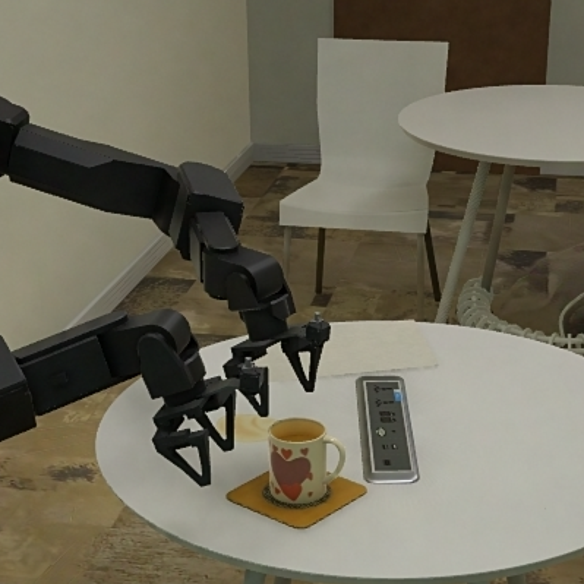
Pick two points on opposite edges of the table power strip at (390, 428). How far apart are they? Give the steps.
Actual size ≈ 8.0 cm
Endpoints: (360, 432), (410, 427)
Size in pixels = √((410 − 360)² + (432 − 427)²) = 50 px
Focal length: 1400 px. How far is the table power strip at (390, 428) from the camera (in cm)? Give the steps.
Depth = focal length × actual size / size in pixels = 1400 × 8.0 / 50 = 224.0 cm
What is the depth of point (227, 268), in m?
1.901
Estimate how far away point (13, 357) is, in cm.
163.6
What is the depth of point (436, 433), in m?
2.156
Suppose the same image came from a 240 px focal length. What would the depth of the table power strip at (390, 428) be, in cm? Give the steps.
Depth = focal length × actual size / size in pixels = 240 × 8.0 / 50 = 38.4 cm
